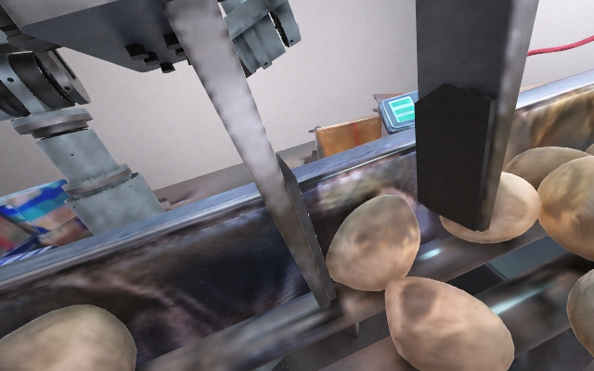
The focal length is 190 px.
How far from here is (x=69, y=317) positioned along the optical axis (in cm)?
7.1

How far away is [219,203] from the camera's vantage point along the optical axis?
0.312 feet

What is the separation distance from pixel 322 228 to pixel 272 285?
43mm

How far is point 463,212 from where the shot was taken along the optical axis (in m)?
0.079

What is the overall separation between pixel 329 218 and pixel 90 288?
10.7cm

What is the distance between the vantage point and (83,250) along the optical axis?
0.086 m

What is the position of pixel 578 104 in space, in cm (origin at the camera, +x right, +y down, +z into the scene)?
(17.4, -5.0, 11.9)

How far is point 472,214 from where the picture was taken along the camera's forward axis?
0.246 ft

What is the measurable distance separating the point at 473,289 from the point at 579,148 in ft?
1.444

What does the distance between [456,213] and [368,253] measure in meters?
0.042

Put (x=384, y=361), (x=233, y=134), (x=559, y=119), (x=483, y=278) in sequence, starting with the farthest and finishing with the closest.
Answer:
(x=483, y=278) → (x=559, y=119) → (x=384, y=361) → (x=233, y=134)

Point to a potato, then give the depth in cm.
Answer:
(384, 234), 7.5 cm

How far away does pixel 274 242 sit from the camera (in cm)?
9.6

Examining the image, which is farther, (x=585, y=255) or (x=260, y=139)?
(x=585, y=255)

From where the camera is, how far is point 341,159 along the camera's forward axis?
0.354ft

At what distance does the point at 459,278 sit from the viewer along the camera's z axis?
46.9cm

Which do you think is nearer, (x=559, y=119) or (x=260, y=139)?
(x=260, y=139)

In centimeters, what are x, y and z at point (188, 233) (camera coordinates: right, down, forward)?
(-4.6, 2.0, 8.2)
